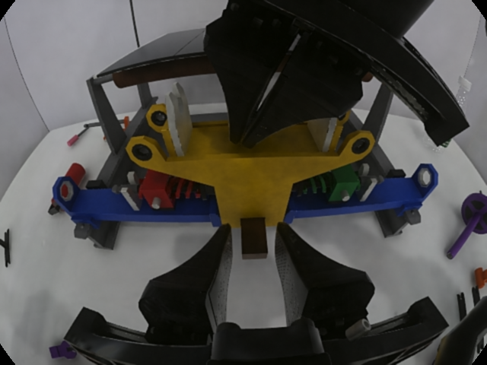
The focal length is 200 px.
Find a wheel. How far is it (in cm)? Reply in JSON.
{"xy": [468, 217], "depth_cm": 17.2}
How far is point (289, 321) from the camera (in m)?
0.074
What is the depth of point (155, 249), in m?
0.190
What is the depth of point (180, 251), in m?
0.190
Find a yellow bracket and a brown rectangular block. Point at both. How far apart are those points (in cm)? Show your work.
Yellow bracket: at (263, 172), depth ~ 11.3 cm
Brown rectangular block: at (254, 239), depth ~ 13.8 cm
Gap in the image plane ~ 4.5 cm
Depth gap = 13.8 - 11.3 = 2.5 cm
Distance = sqrt(gap in the image plane**2 + depth gap**2) = sqrt(4.5**2 + 2.5**2) = 5.1 cm
